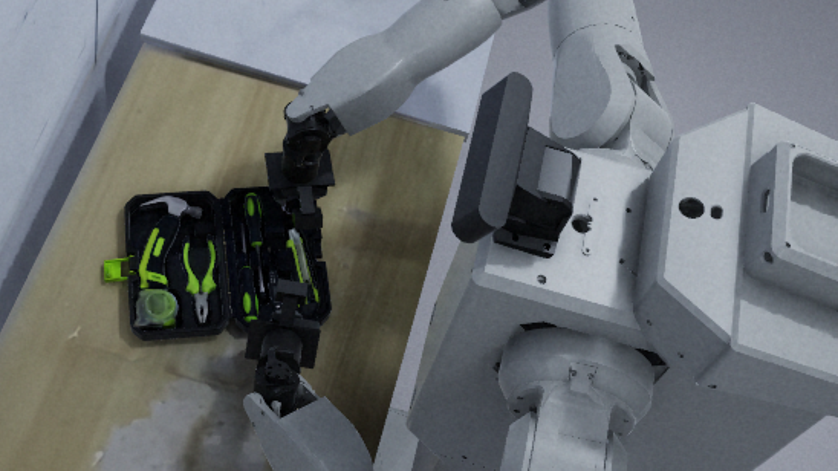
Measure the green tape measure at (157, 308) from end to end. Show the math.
True size ≈ 6.4 cm
Edges: (136, 308), (178, 308)
Apparent size = 178 - 136 = 42 px
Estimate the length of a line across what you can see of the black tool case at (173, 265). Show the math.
True size ≈ 29.3 cm
Edges: (104, 270), (290, 257)
Apparent size = √((290 - 104)² + (270 - 257)²) = 186 px
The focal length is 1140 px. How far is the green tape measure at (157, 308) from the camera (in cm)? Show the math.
Distance = focal length × true size / apparent size = 1140 × 6.4 / 42 = 173.7 cm
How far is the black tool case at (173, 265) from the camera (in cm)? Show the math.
Distance = focal length × true size / apparent size = 1140 × 29.3 / 186 = 179.6 cm
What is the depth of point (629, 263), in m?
1.103
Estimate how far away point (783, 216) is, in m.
0.989
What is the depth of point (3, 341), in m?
1.716
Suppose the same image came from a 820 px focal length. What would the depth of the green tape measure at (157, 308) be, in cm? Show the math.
Distance = focal length × true size / apparent size = 820 × 6.4 / 42 = 125.0 cm
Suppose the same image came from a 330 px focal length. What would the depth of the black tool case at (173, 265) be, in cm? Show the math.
Distance = focal length × true size / apparent size = 330 × 29.3 / 186 = 52.0 cm
